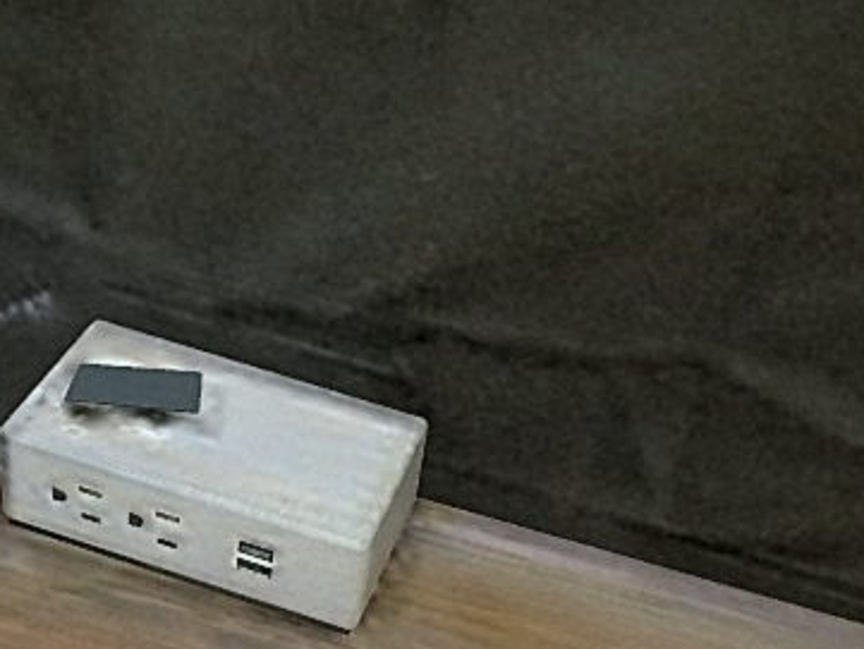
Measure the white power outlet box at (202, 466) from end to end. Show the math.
Physical size ≈ 14.3 cm
Endpoints: (19, 406), (399, 531)
Size in pixels = sqrt((399 - 19)^2 + (531 - 406)^2) = 400 px
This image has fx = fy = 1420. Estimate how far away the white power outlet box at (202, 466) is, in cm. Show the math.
Depth = focal length * physical size / size in pixels = 1420 * 14.3 / 400 = 50.8 cm
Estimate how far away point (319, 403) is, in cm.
53.3
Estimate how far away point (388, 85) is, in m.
0.507
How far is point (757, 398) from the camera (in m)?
0.533
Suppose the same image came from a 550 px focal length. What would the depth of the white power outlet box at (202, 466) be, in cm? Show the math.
Depth = focal length * physical size / size in pixels = 550 * 14.3 / 400 = 19.7 cm
